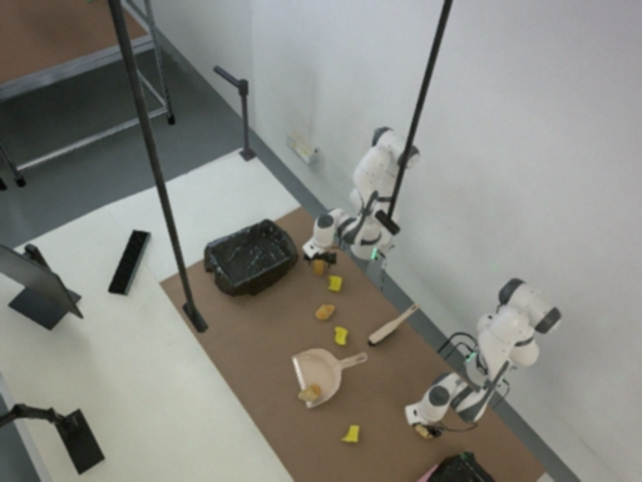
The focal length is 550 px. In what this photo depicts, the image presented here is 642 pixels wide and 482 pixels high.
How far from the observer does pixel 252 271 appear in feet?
7.996

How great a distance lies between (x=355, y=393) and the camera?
7.313ft

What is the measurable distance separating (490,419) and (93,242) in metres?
1.930

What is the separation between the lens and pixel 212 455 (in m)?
2.053

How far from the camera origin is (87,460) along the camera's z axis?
1.999 m

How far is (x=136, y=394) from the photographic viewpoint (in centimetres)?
216.5

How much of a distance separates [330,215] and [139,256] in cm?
92.4

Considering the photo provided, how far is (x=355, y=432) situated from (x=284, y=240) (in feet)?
2.958

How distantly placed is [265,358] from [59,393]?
814mm

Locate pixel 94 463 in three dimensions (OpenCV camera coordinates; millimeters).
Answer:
(-827, 813, 1993)

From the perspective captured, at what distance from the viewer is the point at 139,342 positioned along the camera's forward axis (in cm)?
229.5

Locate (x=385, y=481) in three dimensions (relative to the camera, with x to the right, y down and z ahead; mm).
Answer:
(241, 897, 2040)

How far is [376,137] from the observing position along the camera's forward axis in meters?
2.269

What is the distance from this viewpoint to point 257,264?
246.3cm

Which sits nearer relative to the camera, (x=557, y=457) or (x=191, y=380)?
(x=191, y=380)

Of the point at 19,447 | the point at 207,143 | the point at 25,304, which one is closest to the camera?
the point at 25,304

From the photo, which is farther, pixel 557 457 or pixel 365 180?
pixel 557 457
